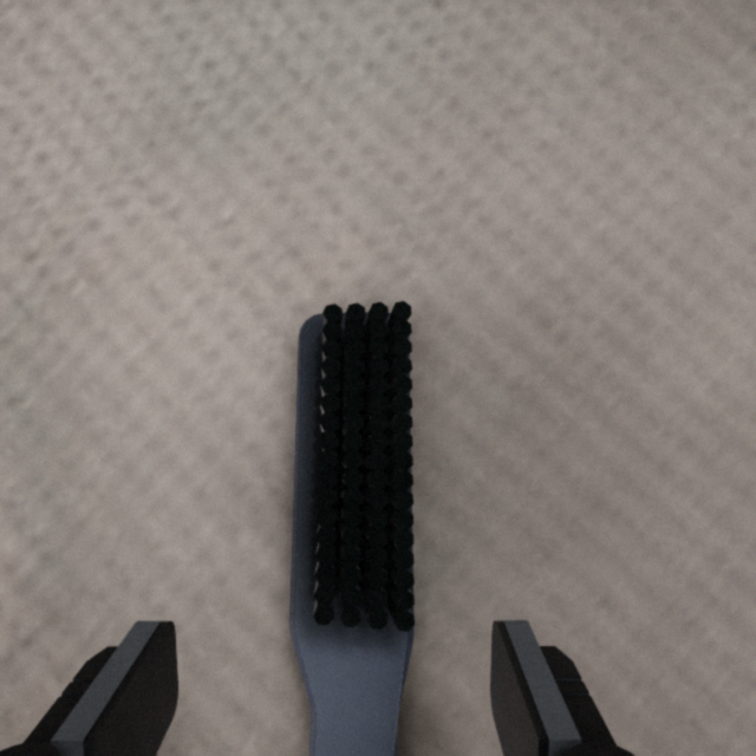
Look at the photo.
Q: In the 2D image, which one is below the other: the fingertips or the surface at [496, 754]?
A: the surface at [496, 754]
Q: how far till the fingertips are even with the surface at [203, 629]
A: 6.0 centimeters
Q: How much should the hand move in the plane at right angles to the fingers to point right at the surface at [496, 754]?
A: right 4.6 centimeters and down 6.4 centimeters
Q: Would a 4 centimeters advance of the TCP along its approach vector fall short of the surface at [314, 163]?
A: yes
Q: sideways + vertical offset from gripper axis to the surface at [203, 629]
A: left 4.6 centimeters and down 2.9 centimeters
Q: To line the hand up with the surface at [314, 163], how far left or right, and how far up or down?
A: left 1.3 centimeters and up 12.1 centimeters
